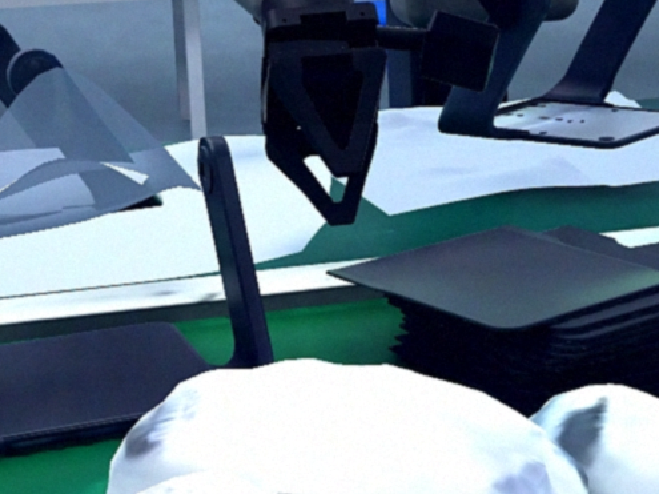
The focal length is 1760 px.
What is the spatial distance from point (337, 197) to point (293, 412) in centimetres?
58.8

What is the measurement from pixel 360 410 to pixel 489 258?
0.27 meters

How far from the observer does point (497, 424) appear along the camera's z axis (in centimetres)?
75.8

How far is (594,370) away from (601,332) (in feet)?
0.10

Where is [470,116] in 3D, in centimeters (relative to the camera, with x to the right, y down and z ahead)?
(10.4, -9.6, 129.2)

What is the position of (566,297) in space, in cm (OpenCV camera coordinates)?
(12.2, 2.6, 91.0)

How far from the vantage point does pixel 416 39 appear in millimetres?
1055

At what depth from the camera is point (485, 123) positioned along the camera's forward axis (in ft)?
4.22

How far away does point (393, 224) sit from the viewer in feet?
4.05

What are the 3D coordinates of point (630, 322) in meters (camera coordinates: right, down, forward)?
(0.152, 0.038, 0.890)

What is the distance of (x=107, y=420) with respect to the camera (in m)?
0.90

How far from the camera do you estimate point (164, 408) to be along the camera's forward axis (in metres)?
0.79

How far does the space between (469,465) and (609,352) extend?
0.696ft

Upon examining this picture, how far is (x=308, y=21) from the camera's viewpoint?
3.301 ft

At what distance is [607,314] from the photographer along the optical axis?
892 mm

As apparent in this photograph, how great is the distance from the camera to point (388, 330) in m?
1.04
